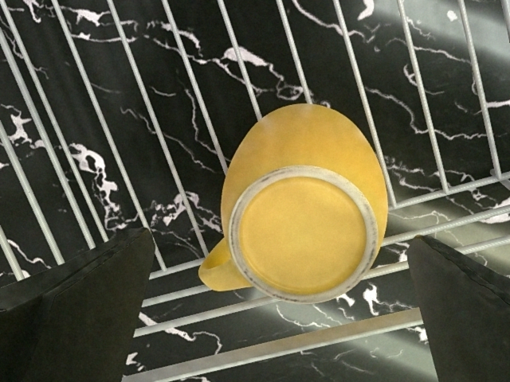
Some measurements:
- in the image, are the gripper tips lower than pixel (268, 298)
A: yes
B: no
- B
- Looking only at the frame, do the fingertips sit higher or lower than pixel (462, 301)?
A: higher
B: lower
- A
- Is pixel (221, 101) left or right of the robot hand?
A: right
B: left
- B
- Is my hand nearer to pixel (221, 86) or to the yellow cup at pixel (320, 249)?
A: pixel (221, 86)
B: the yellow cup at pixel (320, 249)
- B
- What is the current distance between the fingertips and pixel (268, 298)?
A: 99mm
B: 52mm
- A
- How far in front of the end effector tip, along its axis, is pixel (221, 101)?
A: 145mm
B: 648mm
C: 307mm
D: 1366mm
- A
